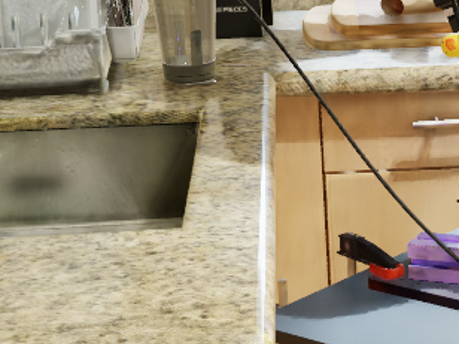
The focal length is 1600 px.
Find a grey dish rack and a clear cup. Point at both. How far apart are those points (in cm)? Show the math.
Grey dish rack: at (70, 61), depth ~ 220.2 cm
Clear cup: at (175, 15), depth ~ 223.5 cm
Offset in the image plane ~ 15.5 cm
Depth offset = 223.5 - 220.2 = 3.3 cm
Total distance = sqrt(offset in the image plane**2 + depth offset**2) = sqrt(15.5**2 + 3.3**2) = 15.8 cm
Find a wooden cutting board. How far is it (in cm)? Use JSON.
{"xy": [321, 29], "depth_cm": 255.7}
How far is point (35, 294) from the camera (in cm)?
147.8
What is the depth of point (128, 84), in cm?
228.7
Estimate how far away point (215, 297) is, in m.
1.461
